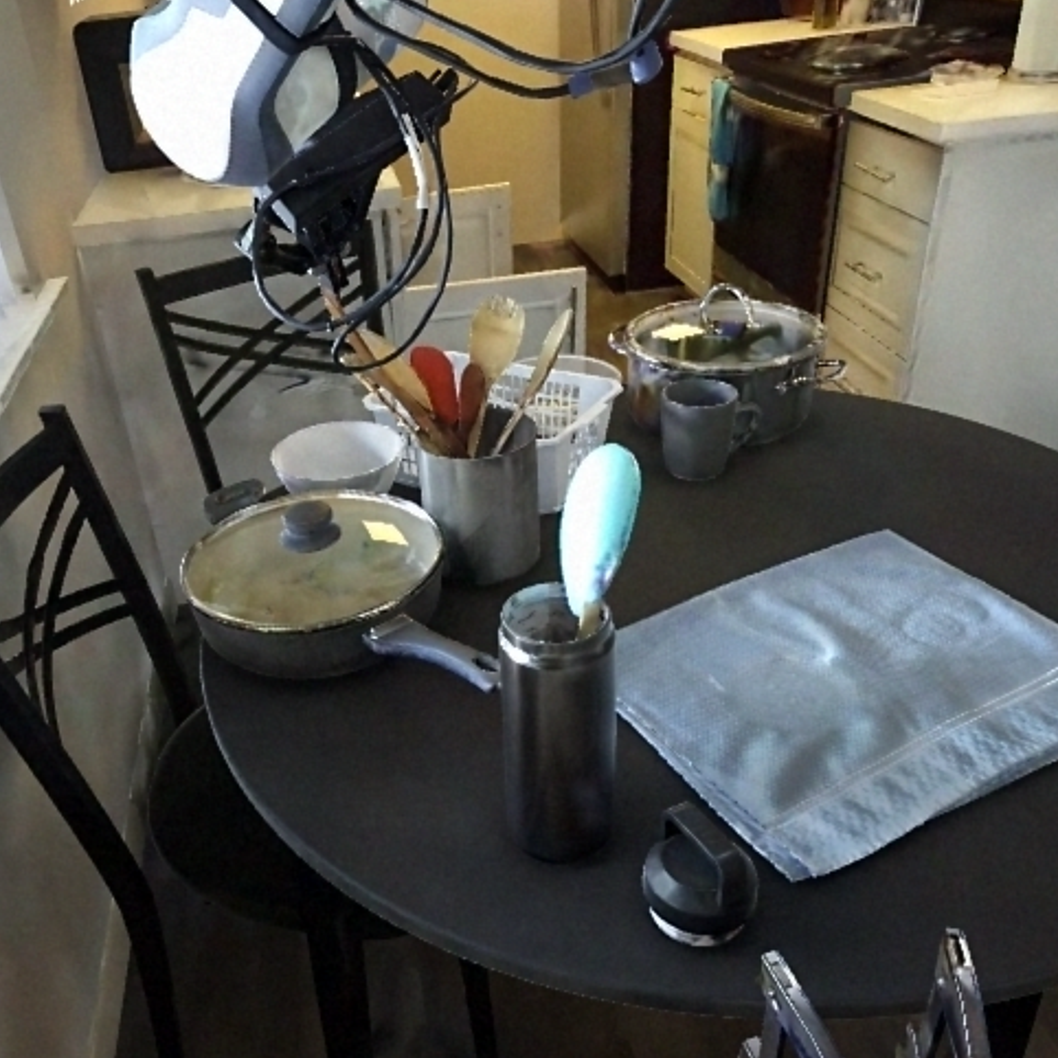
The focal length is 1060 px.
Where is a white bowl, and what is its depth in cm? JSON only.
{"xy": [312, 451], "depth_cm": 131.6}
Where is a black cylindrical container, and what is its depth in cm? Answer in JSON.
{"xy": [567, 784], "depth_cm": 76.6}
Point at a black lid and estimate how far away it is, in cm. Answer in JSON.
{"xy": [710, 909], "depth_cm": 71.5}
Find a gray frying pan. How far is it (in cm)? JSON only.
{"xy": [328, 650], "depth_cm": 99.9}
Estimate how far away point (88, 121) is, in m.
2.370
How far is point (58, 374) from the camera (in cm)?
182.4
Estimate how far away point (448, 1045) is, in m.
1.541
